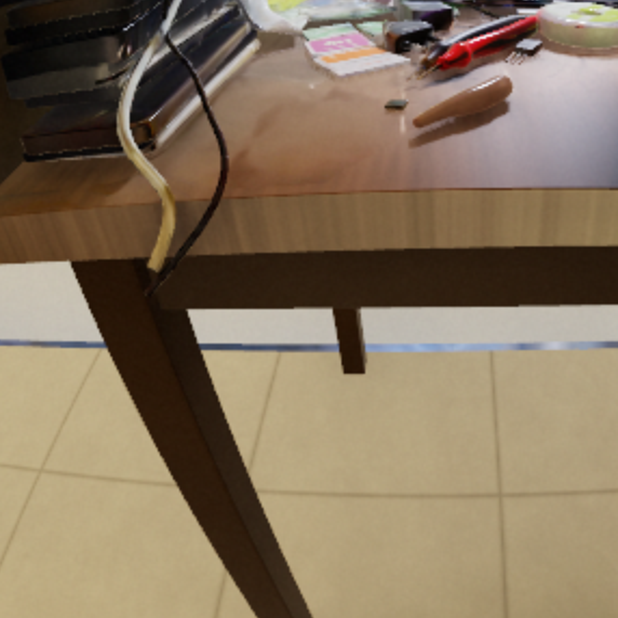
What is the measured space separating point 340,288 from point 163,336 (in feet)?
0.352

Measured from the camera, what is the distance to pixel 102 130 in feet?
0.838

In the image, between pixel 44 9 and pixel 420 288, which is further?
pixel 420 288

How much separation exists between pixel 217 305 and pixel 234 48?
145mm

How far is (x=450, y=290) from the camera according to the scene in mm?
311

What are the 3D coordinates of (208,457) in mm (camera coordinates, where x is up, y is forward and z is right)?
(-99, 422, -69)

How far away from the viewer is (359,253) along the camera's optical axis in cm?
30.6

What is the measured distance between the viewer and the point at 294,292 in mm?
329

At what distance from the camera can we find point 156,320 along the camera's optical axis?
349 millimetres

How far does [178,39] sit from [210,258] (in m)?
0.116

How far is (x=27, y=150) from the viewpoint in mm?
267

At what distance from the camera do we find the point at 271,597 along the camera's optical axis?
56.5 cm

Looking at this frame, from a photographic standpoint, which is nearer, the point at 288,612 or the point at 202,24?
the point at 202,24

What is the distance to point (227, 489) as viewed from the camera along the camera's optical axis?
1.473ft

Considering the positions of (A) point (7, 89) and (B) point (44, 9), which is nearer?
(B) point (44, 9)

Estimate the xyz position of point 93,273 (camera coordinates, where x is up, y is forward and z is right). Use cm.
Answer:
(1.8, 33.1, -11.5)

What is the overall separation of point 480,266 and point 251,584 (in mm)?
396
